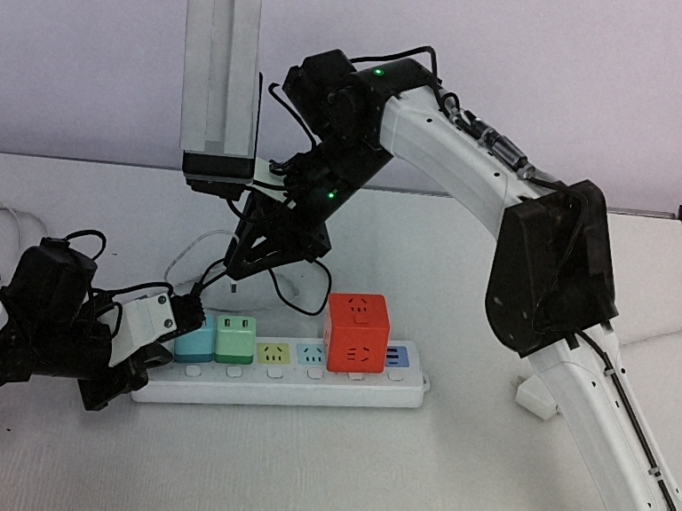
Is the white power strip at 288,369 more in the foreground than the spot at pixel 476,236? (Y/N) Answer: Y
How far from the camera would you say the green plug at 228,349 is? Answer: Depth: 5.4 ft.
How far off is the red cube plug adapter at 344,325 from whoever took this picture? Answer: Approximately 5.4 ft.
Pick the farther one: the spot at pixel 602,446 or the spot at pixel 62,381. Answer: That would be the spot at pixel 62,381.
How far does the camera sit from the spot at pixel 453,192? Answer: It's 4.5 ft away.
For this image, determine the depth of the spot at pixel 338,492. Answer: Estimated at 5.1 ft.
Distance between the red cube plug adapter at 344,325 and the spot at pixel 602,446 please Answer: Around 1.3 ft.
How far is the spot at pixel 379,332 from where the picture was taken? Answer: Its depth is about 5.4 ft.
